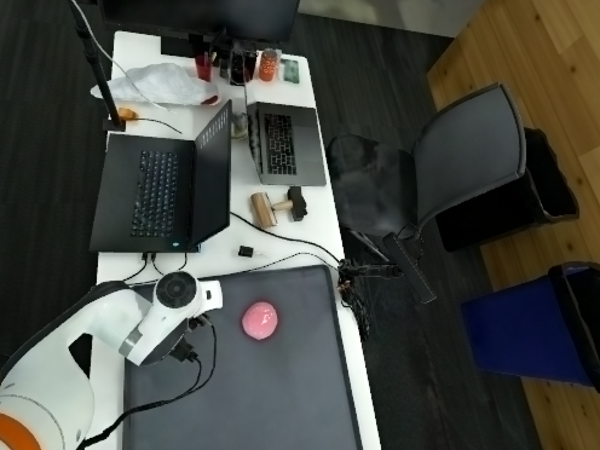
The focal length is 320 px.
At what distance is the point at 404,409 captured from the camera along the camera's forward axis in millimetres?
1768

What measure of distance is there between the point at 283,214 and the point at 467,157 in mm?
773

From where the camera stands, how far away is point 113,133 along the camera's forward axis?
42.52 inches

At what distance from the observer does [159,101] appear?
1152mm

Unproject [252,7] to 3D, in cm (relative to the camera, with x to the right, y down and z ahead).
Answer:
(-17.1, -79.9, 118.1)

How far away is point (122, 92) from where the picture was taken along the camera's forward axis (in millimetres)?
1111

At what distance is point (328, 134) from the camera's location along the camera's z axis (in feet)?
7.59

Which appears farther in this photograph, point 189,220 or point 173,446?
point 189,220

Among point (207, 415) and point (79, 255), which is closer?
point (207, 415)

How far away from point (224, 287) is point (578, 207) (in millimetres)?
1796

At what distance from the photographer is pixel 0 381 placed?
42.4 cm

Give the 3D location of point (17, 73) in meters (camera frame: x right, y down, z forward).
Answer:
(-1.574, -0.856, 1.882)

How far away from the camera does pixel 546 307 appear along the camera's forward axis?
1518 mm

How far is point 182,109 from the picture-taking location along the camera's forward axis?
120.0 cm

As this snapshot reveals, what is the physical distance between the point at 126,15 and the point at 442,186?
132.1cm

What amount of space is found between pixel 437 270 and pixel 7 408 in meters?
2.18

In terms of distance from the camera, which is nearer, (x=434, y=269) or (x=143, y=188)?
(x=143, y=188)

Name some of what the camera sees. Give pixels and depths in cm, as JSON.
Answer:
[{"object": "white plastic bag", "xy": [184, 88], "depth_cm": 112.9}, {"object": "black laptop", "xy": [139, 215], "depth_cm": 100.6}, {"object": "wooden hand roller", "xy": [299, 203], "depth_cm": 114.4}, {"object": "grey laptop", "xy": [294, 155], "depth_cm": 124.2}]
